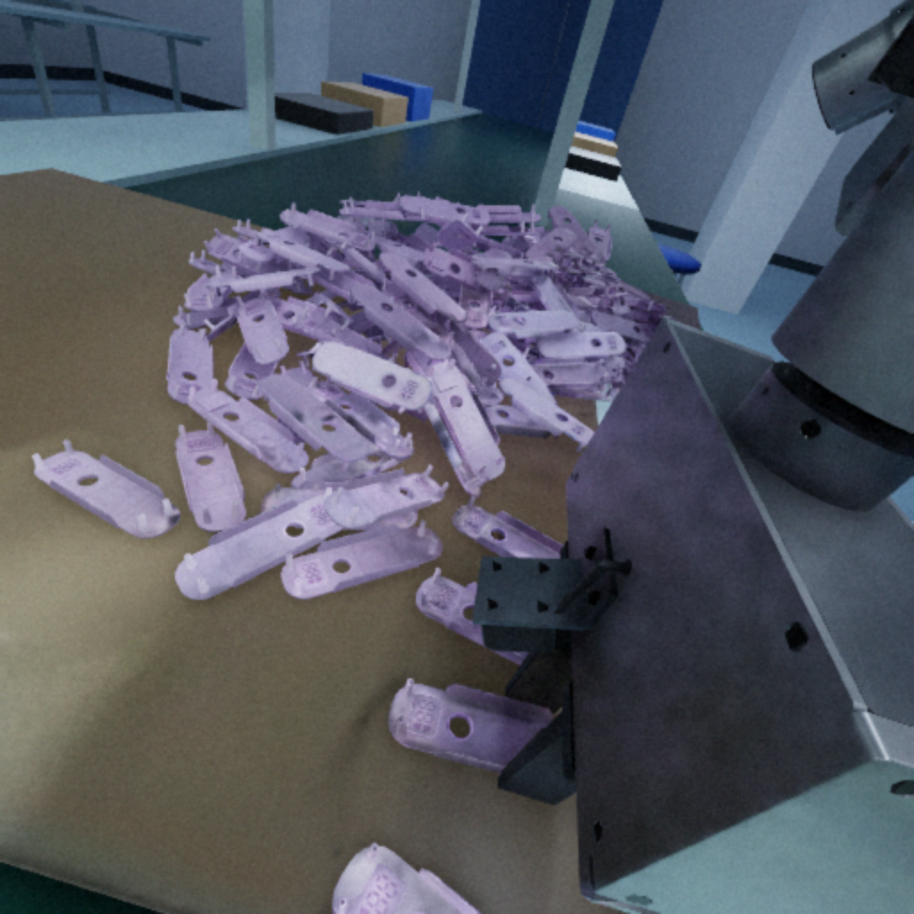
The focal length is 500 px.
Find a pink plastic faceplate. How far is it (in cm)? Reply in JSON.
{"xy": [491, 743], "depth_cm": 22.3}
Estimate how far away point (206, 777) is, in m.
0.197
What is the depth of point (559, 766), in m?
0.182
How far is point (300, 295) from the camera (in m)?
0.559
